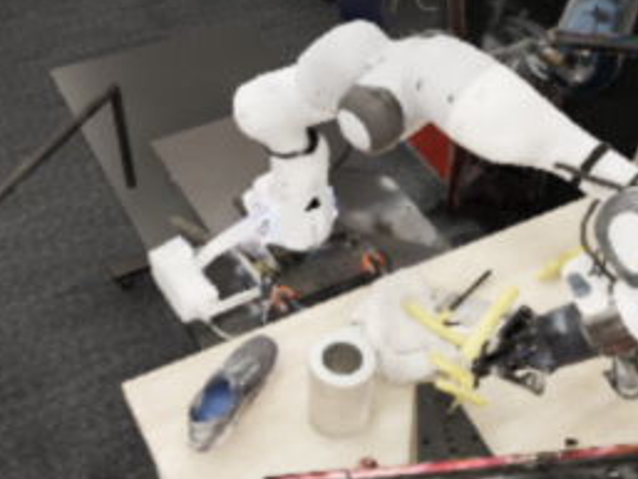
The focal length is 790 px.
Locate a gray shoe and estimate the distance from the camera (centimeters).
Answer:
(244, 361), 128.7 centimeters

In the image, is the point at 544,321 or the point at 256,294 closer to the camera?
the point at 544,321

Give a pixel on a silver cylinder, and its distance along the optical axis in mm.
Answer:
(336, 395), 1166 mm

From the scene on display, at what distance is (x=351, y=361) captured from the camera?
123.2cm

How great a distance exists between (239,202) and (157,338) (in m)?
0.880

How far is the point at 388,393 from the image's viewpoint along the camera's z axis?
4.338 ft

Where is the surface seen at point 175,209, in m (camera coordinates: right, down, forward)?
(-0.325, -0.066, 1.775)

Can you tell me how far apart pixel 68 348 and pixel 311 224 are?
1.156 metres

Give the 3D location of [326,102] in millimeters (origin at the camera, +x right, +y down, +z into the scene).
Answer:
(11, -218, 1286)

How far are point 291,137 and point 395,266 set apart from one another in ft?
1.340

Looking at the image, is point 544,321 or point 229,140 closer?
point 544,321

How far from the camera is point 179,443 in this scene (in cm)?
124.0

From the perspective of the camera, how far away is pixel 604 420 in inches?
51.28

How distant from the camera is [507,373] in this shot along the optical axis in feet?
3.401

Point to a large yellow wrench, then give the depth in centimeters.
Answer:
(510, 296), 101.6 centimeters

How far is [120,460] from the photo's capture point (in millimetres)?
2144

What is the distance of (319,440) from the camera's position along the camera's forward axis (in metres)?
1.254

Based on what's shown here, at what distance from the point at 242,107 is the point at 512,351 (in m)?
0.632

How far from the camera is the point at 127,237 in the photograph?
9.016 feet

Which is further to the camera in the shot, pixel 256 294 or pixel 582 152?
pixel 256 294
